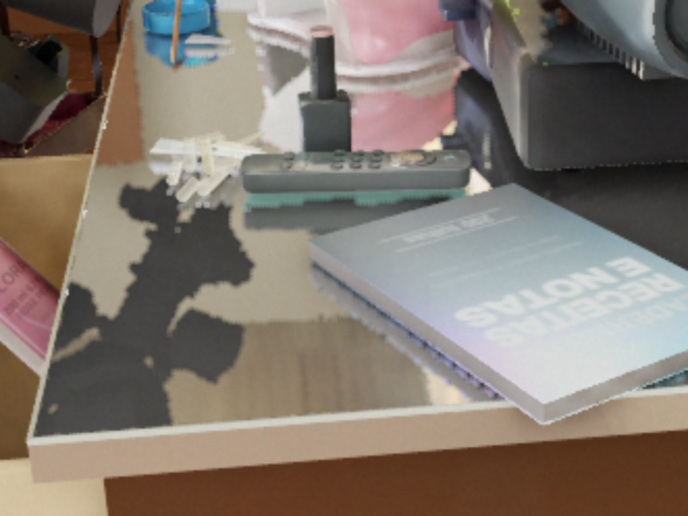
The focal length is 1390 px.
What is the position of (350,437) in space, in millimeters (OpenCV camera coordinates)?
(3, 82, 637)

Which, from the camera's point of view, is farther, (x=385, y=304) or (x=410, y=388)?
(x=385, y=304)

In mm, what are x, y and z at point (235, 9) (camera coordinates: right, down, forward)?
(-100, -230, 1286)

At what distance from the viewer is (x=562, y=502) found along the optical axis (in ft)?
2.42

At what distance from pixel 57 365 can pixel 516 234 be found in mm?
259

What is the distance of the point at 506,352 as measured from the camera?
25.66 inches

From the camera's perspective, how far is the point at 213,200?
0.87m

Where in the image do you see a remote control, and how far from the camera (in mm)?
(375, 177), 853 mm

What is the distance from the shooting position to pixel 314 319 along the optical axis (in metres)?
0.72

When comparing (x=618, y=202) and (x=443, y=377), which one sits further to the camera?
(x=618, y=202)

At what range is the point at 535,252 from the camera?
0.75 metres

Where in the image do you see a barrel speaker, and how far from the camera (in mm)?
[662, 11], 740 mm

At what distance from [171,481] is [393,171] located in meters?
0.25

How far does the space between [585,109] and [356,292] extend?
208 mm

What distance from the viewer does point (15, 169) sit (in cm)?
113.8

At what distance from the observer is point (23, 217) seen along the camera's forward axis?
1.16 metres

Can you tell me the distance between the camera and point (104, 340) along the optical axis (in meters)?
0.71

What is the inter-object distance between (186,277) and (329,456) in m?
0.17

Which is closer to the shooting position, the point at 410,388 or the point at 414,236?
the point at 410,388

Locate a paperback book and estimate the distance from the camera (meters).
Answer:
[568, 279], 0.719 meters
